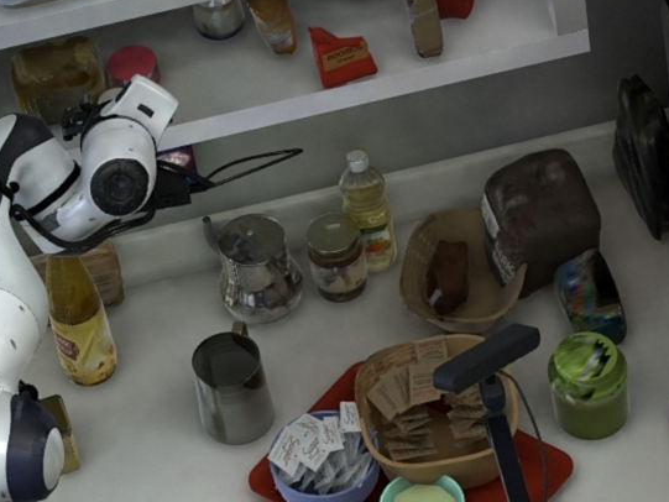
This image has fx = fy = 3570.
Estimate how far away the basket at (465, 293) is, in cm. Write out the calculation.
True size ≈ 17.1 cm
Edge pixels: (404, 254), (522, 284)
Apparent size = √((522 - 404)² + (284 - 254)²) = 122 px
Depth = focal length × true size / apparent size = 3570 × 17.1 / 122 = 500.4 cm
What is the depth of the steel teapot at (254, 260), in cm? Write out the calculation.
True size ≈ 15.4 cm
Edge pixels: (242, 215), (271, 322)
Apparent size = √((271 - 242)² + (322 - 215)²) = 111 px
Depth = focal length × true size / apparent size = 3570 × 15.4 / 111 = 495.3 cm
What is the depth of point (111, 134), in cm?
421.2
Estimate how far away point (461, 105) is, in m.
4.90
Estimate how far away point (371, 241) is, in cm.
491.8
